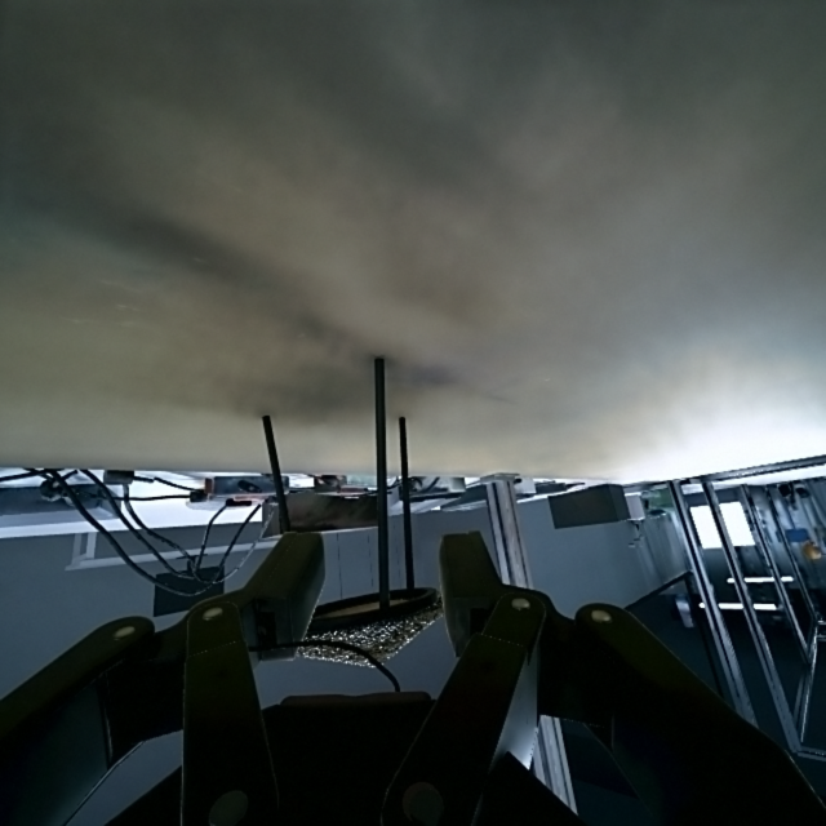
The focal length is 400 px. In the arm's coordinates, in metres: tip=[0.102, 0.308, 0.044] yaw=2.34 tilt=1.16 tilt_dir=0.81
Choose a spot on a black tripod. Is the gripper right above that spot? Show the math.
Black tripod: at (331, 622)
Going straight down, the gripper lands at: (363, 340)
Offset right in the image ≈ -0.033 m
Offset up in the image ≈ -0.041 m
Image right, in the arm's axes = (cos(yaw), sin(yaw)) = (cos(2.34), sin(2.34)) = (-0.696, 0.718)
Image up, in the arm's axes = (-sin(yaw), cos(yaw)) = (-0.718, -0.696)
Move = offset right × image right + offset up × image up = -0.033 × (-0.696, 0.718) + (-0.041) × (-0.718, -0.696) = (0.052, 0.005) m
Target = tip + move = (0.102, 0.308) + (0.052, 0.005) = (0.154, 0.313) m
Distance to move = √(0.052² + 0.005²) = 0.052 m
Lined up (within 0.02 m)? 0.052 ≥ 0.02, so no
